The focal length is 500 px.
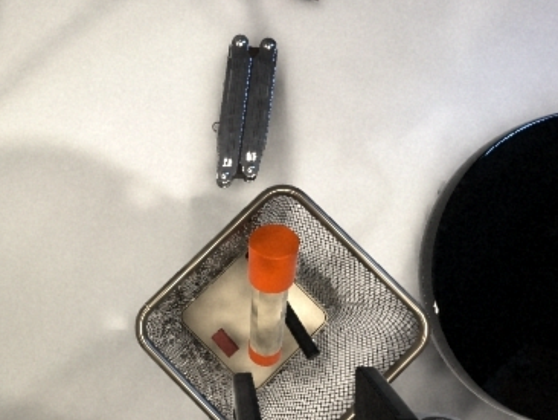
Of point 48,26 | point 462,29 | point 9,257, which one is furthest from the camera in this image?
point 462,29

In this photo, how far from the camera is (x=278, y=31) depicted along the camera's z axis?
354mm

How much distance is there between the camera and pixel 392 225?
342mm

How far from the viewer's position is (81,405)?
0.962 ft

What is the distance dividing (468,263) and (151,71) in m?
0.238

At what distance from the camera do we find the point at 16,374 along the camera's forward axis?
290 millimetres

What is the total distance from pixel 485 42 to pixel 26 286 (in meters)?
0.345

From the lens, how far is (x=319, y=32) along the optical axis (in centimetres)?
35.8

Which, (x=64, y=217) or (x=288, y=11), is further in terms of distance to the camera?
(x=288, y=11)

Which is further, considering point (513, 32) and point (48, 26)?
point (513, 32)

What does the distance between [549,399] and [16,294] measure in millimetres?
337

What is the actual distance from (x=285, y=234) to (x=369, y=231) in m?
0.108

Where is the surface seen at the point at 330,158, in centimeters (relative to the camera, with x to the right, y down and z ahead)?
(3.1, -3.3, 34.4)

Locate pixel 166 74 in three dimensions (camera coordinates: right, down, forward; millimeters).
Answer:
(-77, -91, 339)

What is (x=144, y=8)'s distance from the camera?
34.4 centimetres

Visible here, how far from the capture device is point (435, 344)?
329 millimetres

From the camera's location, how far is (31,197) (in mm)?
312
